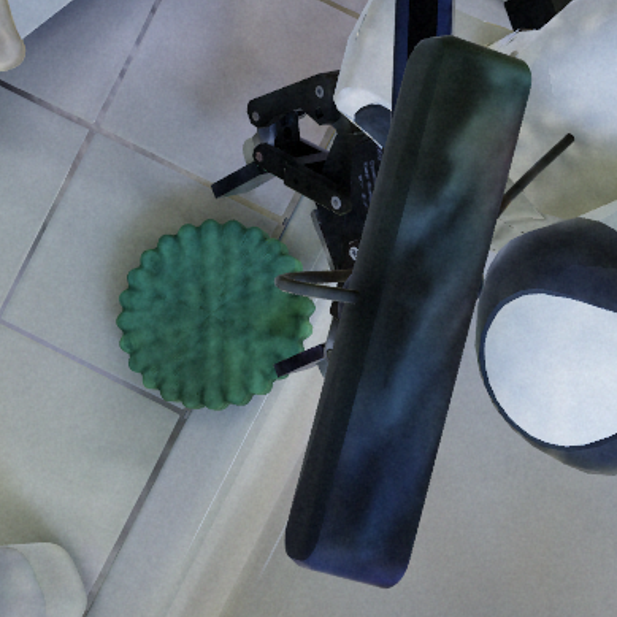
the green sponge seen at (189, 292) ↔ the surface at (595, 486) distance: 0.33 m
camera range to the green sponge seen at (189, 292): 1.39 m
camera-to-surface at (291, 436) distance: 1.53 m
